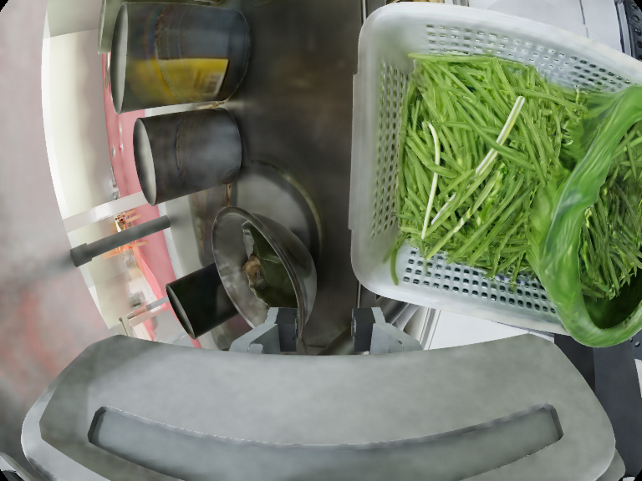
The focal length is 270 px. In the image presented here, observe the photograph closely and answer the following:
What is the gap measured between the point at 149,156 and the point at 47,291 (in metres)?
0.218

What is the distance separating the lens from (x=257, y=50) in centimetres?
25.9

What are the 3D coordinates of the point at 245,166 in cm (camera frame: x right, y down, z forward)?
(-10.1, -9.9, 34.6)

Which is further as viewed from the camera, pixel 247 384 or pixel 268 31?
pixel 268 31

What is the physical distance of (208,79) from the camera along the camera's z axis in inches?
10.14

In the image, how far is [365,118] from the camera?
0.199 metres

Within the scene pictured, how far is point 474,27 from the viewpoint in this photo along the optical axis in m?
0.137

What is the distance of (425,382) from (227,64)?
341 mm

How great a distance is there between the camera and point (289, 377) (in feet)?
0.257

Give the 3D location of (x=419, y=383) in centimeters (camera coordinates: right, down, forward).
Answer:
(3.1, 4.5, 7.4)

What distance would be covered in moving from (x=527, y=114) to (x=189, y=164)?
13.40 inches

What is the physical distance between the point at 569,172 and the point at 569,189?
0.49 inches

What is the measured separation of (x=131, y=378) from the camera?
6.8 centimetres

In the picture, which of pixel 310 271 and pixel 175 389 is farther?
pixel 310 271

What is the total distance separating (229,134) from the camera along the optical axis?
0.316 m

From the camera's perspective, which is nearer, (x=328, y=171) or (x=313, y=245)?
(x=328, y=171)

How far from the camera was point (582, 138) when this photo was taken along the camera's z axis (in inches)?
5.07

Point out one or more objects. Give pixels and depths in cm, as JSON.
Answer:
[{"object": "green bean", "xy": [532, 128], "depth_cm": 14.8}, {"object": "dark grey can", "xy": [185, 146], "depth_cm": 27.5}, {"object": "metal bowl", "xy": [228, 231], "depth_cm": 33.3}]
